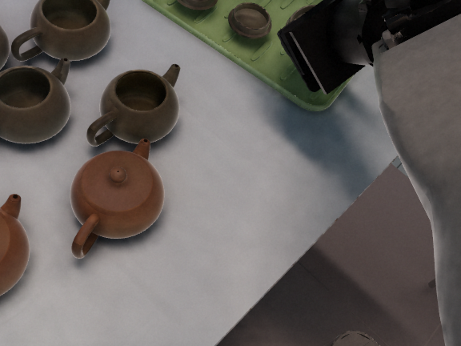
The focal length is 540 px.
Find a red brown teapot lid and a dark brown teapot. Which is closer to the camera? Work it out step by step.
Red brown teapot lid: at (130, 175), depth: about 45.9 cm
Dark brown teapot: at (151, 95), depth: about 55.7 cm
Comparison: 45.9 < 55.7
Closer: red brown teapot lid
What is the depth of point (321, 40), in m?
0.470
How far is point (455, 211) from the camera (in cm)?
22.2
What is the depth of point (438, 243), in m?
0.232
